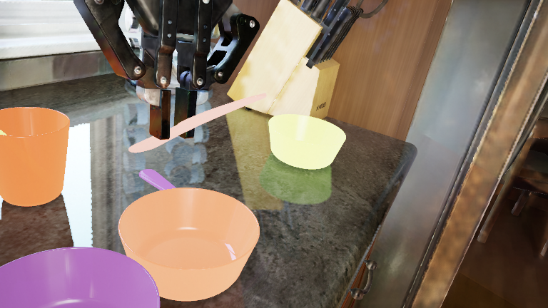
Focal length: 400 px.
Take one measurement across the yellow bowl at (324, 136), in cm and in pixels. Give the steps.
Physical size ~ 10.5 cm
Edge pixels: (269, 133), (338, 150)
Size in pixels = sqrt((338 - 269)**2 + (150 - 133)**2) = 71 px
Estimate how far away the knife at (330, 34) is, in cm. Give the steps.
Physical size ~ 11.8 cm
Edge pixels: (308, 67), (348, 8)
Size in pixels = sqrt((348 - 308)**2 + (67 - 8)**2) = 71 px
Distance = focal length * physical size / size in pixels = 400 * 11.8 / 71 = 66.5 cm
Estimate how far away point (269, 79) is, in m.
0.75
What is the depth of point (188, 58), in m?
0.29
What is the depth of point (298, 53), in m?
0.71
